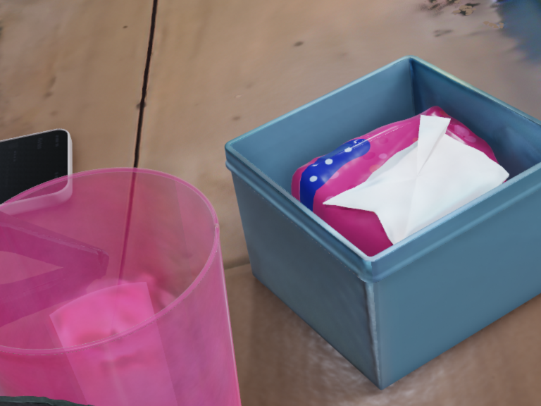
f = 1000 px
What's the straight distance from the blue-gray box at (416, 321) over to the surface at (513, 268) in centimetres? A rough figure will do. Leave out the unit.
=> 6
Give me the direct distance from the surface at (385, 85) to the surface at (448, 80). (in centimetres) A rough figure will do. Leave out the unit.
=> 3
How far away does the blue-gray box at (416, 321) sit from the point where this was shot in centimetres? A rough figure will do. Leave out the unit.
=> 44
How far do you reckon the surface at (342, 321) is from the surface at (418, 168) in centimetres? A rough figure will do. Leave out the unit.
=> 8
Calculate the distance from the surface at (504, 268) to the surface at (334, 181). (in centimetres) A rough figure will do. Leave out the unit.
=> 9
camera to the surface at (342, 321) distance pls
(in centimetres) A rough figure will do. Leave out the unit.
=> 45
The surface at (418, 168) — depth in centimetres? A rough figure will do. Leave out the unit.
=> 45
